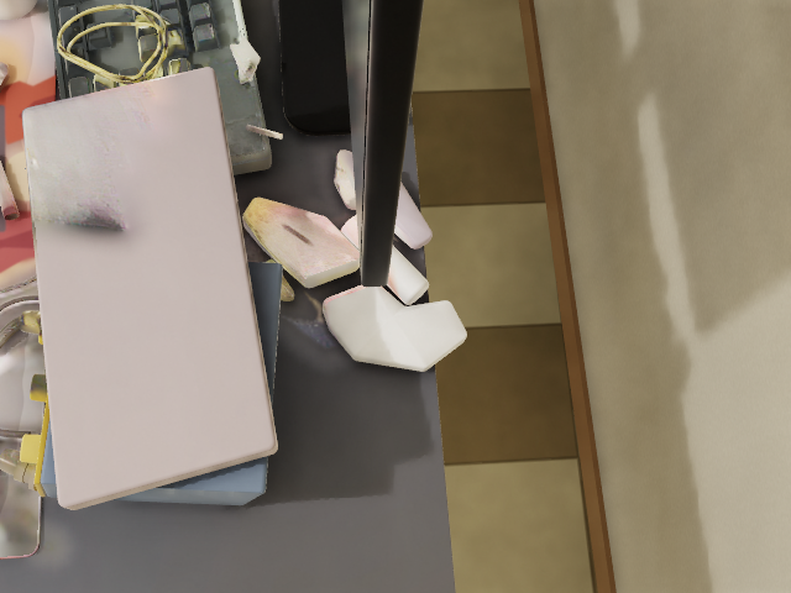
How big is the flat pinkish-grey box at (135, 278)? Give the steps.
Physical span ≈ 26.4 cm
Opposite edges: (105, 90), (169, 482)
Apparent span = √((169 − 105)² + (482 − 90)²) = 397 px
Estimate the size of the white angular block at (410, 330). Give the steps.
Physical span ≈ 10.4 cm
Opposite edges: (325, 317), (465, 339)
Apparent span = √((465 − 325)² + (339 − 317)²) = 142 px
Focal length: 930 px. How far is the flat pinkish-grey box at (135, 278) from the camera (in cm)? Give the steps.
Distance = focal length × physical span / apparent span = 930 × 26.4 / 397 = 61.8 cm
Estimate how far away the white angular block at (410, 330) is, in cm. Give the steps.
Distance = focal length × physical span / apparent span = 930 × 10.4 / 142 = 68.1 cm
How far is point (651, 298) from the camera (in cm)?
108.7
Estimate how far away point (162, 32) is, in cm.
71.0
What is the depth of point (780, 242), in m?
0.770
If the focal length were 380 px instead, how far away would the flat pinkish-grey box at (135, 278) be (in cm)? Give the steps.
Distance = focal length × physical span / apparent span = 380 × 26.4 / 397 = 25.3 cm
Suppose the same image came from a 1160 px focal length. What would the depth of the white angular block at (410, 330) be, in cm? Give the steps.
Distance = focal length × physical span / apparent span = 1160 × 10.4 / 142 = 85.0 cm
